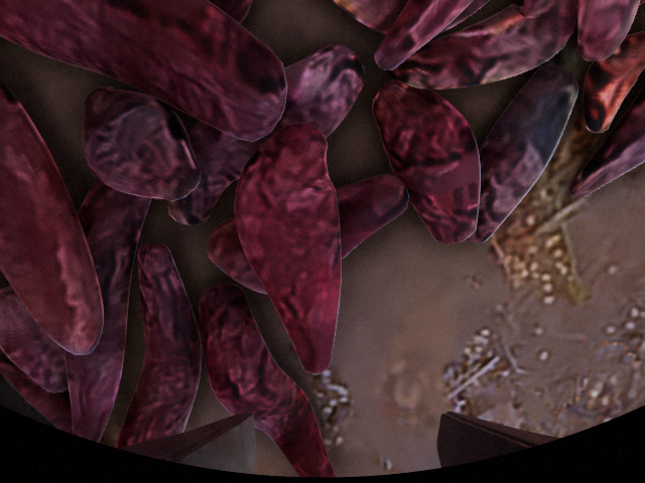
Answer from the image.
Prompt: What's the as-the-crow-flies distance from the red chili at (300,231) to the elongated vegetable at (518,130)?
1: 12.0 cm 2: 17.2 cm 3: 24.6 cm 4: 8.3 cm
Response: 4: 8.3 cm

Prompt: Need depth of the elongated vegetable at (518,130) from the camera.
1: 18.8 cm 2: 9.2 cm
Response: 1: 18.8 cm

Prompt: 10 cm: is the red chili at (300,231) farther than that from the camera?
1: No 2: Yes
Response: 2: Yes

Prompt: checking depth order, point (599,33) or point (293,385) nearer the camera?
1: point (293,385) 2: point (599,33)
Response: 2: point (599,33)

